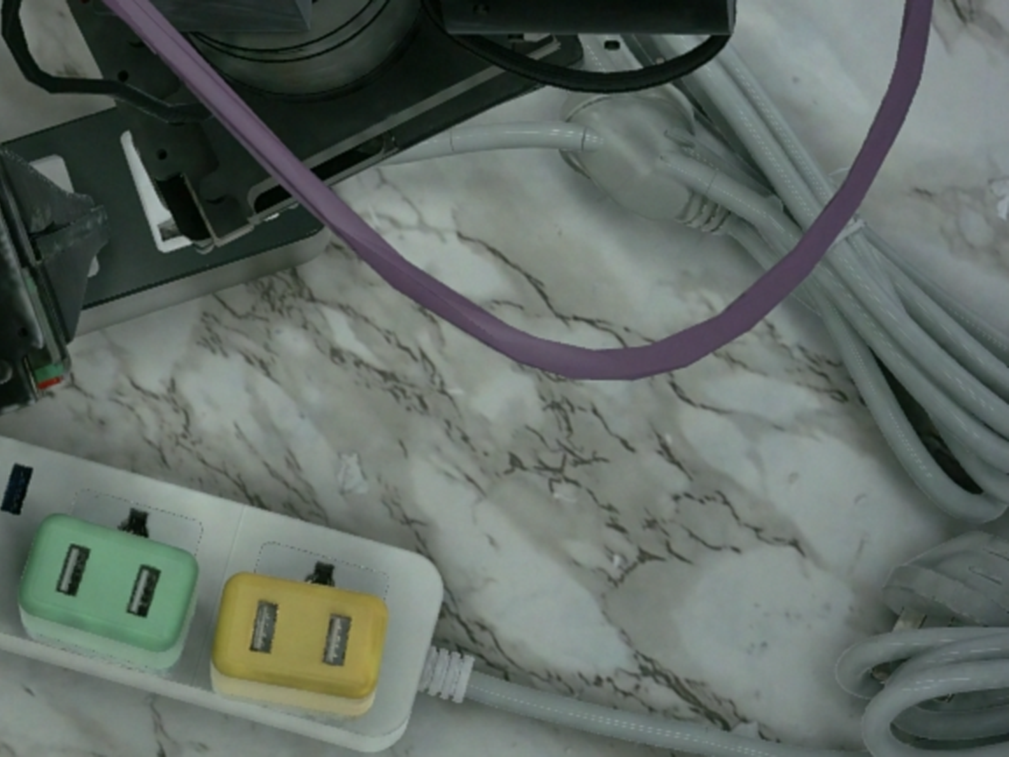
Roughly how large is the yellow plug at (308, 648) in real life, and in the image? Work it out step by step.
True size ≈ 4.1 cm
Endpoints: (215, 632), (381, 661)
Apparent size = √((381 − 215)² + (661 − 632)²) = 169 px
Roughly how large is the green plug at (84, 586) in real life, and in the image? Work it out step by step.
True size ≈ 4.5 cm
Endpoints: (24, 569), (192, 619)
Apparent size = √((192 − 24)² + (619 − 569)²) = 175 px
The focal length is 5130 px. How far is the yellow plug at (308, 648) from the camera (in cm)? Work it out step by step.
Depth = focal length × true size ÷ apparent size = 5130 × 4.1 ÷ 169 = 124.5 cm
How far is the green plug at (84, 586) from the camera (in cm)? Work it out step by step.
Depth = focal length × true size ÷ apparent size = 5130 × 4.5 ÷ 175 = 131.9 cm
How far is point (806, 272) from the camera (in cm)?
100.8
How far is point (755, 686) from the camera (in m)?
1.338
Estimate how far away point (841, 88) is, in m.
1.371
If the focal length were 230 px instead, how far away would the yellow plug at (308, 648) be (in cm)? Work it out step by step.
Depth = focal length × true size ÷ apparent size = 230 × 4.1 ÷ 169 = 5.6 cm
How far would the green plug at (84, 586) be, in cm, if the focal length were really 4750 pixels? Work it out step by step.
Depth = focal length × true size ÷ apparent size = 4750 × 4.5 ÷ 175 = 122.1 cm
